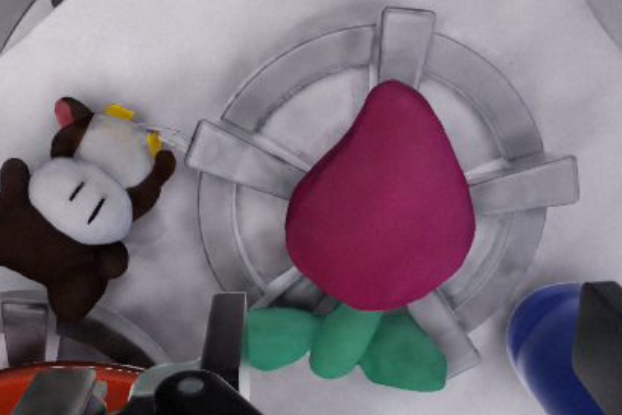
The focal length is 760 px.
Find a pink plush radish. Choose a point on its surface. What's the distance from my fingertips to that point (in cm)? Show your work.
Where the fingertips would meet: pixel (406, 310), depth ≈ 17.2 cm
Pink plush radish: pixel (358, 250), depth ≈ 23.2 cm
Ahead = object depth - fingertip depth = 23.2 - 17.2 = 6.0 cm
Right of the fingertips ≈ -0.5 cm
Down from the fingertips ≈ -1.7 cm
Straight-line distance = √(ahead² + right² + down²) = √(6.0² + (-0.5)² + (-1.7)²) = 6.3 cm
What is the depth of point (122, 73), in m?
0.27
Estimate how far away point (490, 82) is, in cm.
26.2
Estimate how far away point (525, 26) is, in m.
0.27
